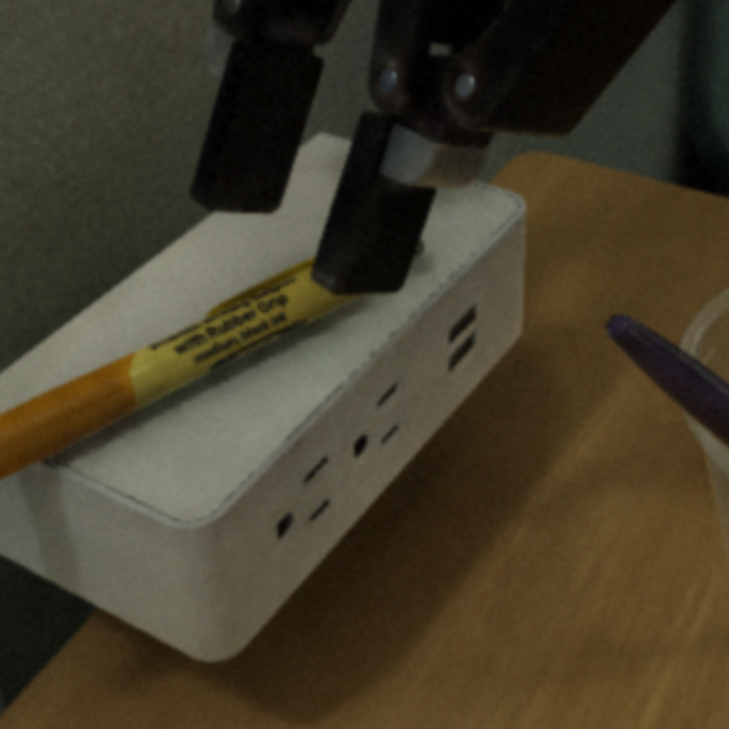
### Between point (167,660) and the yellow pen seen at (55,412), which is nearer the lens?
yellow pen seen at (55,412)

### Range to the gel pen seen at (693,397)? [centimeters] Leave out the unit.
26

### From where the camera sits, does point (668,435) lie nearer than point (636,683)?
no

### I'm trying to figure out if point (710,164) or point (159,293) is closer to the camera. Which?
point (159,293)

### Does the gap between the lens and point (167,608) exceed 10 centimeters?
yes

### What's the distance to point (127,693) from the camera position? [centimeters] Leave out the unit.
33

